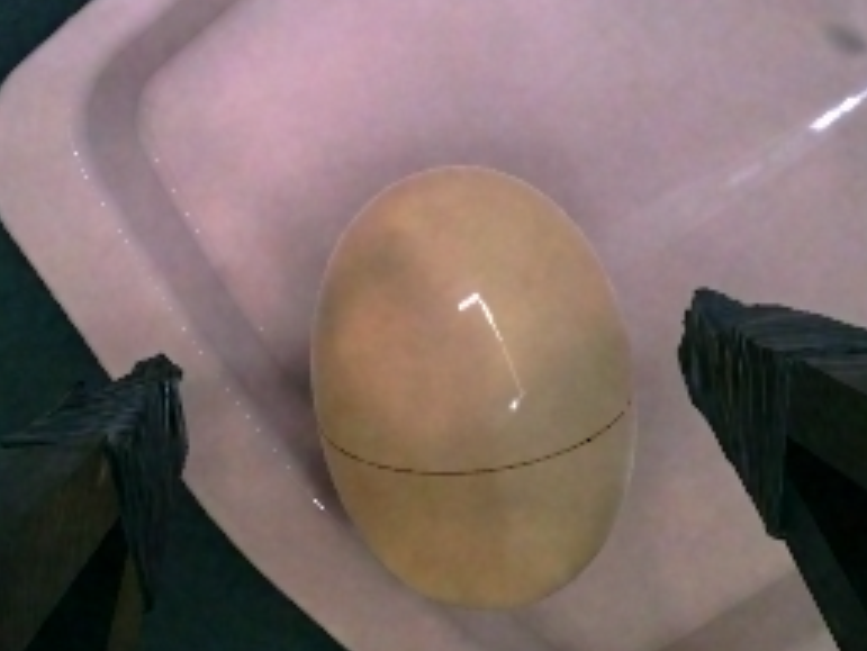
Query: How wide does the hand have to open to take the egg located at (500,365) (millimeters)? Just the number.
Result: 39
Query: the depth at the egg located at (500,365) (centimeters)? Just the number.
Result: 13.4
